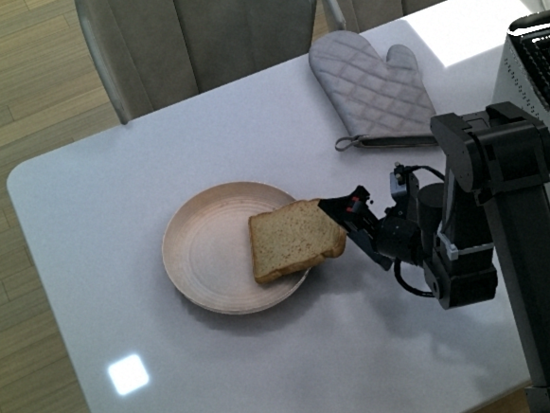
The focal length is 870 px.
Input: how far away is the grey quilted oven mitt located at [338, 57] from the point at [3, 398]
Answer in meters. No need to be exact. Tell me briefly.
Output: ~1.1 metres
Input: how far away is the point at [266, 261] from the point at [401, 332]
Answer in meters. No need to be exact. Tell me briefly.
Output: ~0.2 metres
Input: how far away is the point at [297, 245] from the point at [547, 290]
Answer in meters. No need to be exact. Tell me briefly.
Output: ~0.5 metres
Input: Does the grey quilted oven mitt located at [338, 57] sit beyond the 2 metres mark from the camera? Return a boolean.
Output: false
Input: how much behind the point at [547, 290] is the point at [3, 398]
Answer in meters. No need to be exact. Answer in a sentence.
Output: The point at [3, 398] is 1.2 metres farther back.
